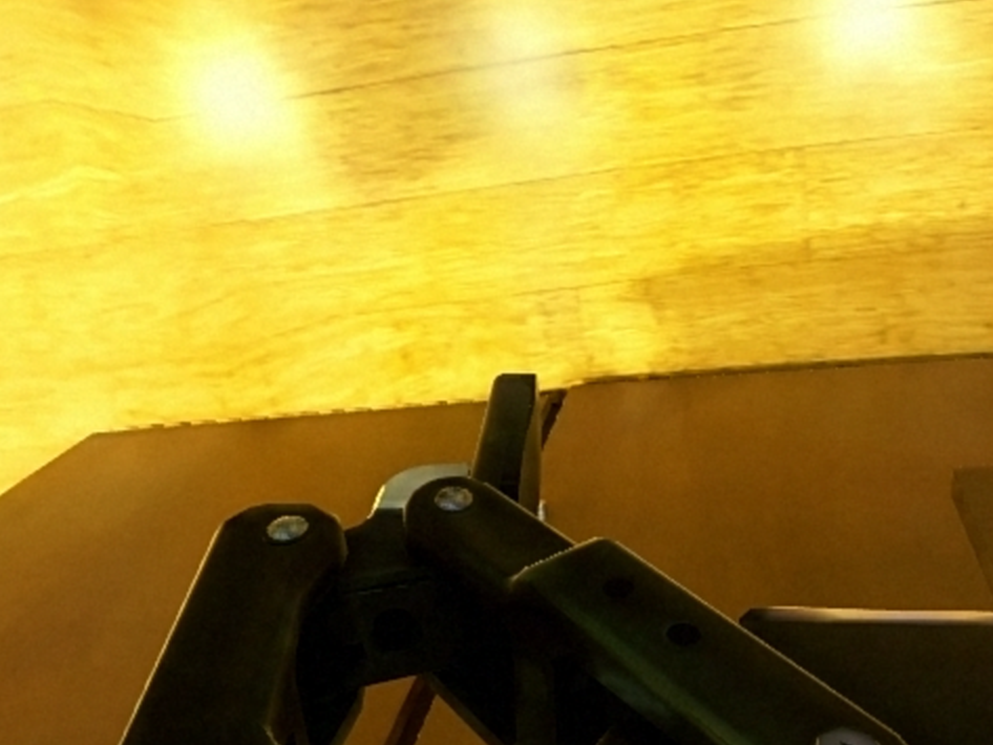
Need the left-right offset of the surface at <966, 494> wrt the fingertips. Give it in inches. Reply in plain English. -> Roughly 5.6 in right.
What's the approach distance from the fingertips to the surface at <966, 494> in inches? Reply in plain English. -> That'd be 9.0 in.
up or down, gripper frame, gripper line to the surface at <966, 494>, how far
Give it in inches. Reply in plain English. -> Looks like 6.6 in down.
